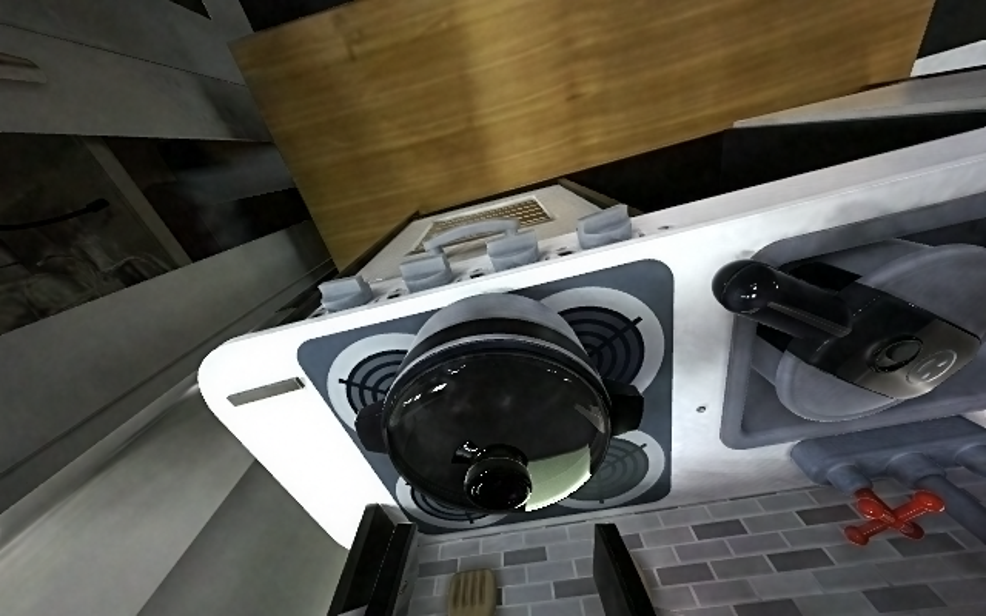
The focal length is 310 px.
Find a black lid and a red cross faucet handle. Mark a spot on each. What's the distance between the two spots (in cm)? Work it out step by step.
Black lid: pixel (501, 418), depth ≈ 13.6 cm
Red cross faucet handle: pixel (905, 513), depth ≈ 20.8 cm
Offset in the image plane ≈ 29.0 cm
Depth offset = 20.8 - 13.6 = 7.2 cm
Distance = √(offset in the image plane² + depth offset²) = √(29.0² + 7.2²) = 29.9 cm
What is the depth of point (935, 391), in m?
0.245
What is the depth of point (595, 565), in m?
0.105
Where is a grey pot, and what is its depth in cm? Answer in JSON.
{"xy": [429, 341], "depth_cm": 15.2}
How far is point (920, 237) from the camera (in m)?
0.249
